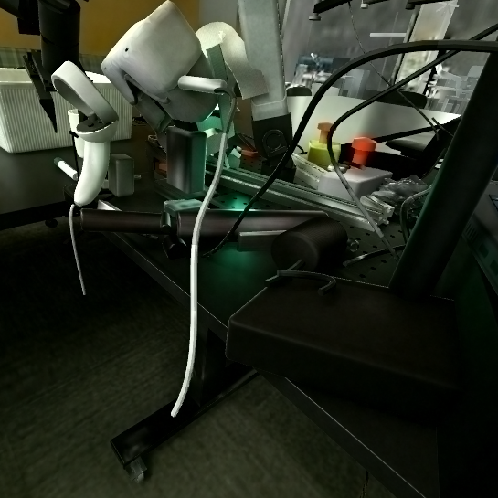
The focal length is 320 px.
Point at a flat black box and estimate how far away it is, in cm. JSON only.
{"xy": [422, 343], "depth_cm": 22.1}
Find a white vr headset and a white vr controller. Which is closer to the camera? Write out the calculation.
White vr headset: at (147, 72), depth ≈ 35.4 cm
White vr controller: at (93, 105), depth ≈ 39.0 cm
Compare the depths: 35.4 < 39.0
Answer: white vr headset
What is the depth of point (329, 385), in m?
0.225
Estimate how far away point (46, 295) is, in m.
1.405
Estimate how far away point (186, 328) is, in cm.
131.4
